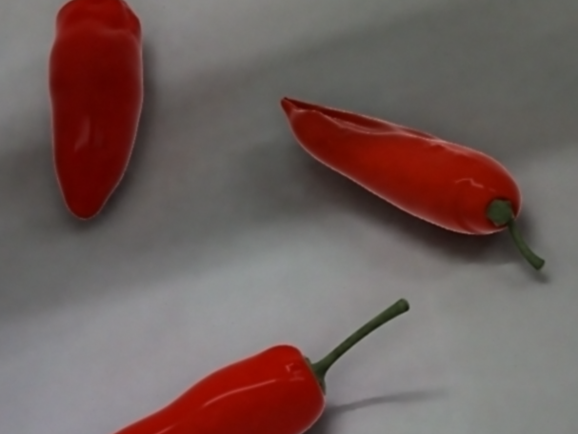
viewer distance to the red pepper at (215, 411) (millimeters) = 1059
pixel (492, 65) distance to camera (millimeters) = 1213
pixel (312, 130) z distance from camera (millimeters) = 1165
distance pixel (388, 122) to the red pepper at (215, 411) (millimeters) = 179
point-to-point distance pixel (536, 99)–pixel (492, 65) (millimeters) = 33
